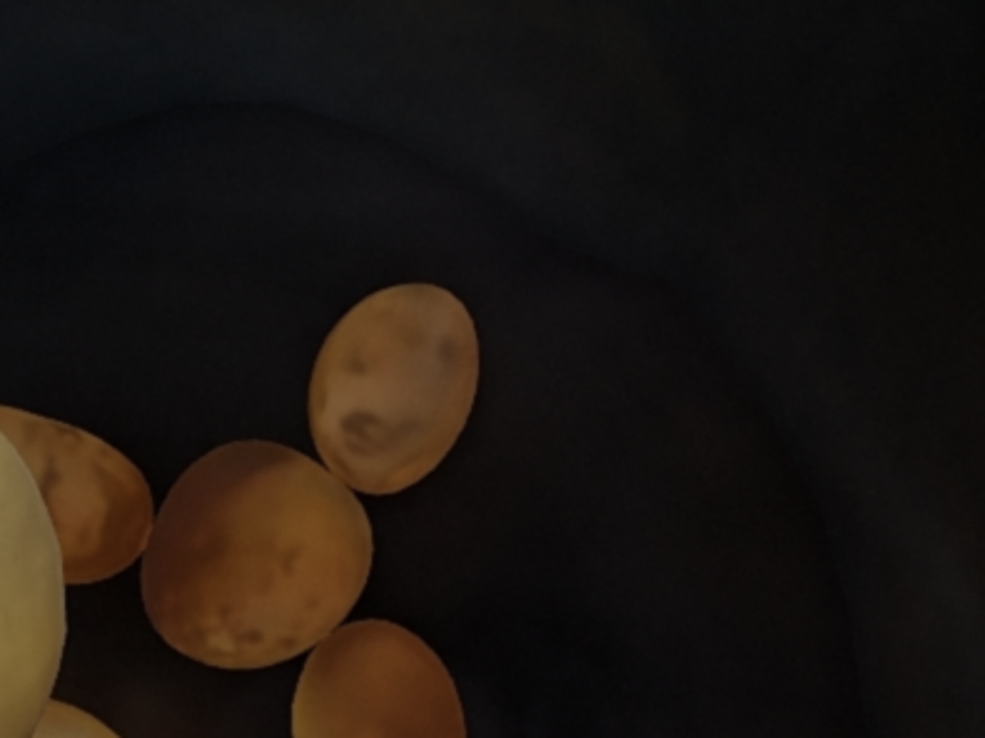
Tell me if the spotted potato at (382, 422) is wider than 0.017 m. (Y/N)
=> Y
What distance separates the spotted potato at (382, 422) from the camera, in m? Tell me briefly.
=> Its depth is about 0.286 m.
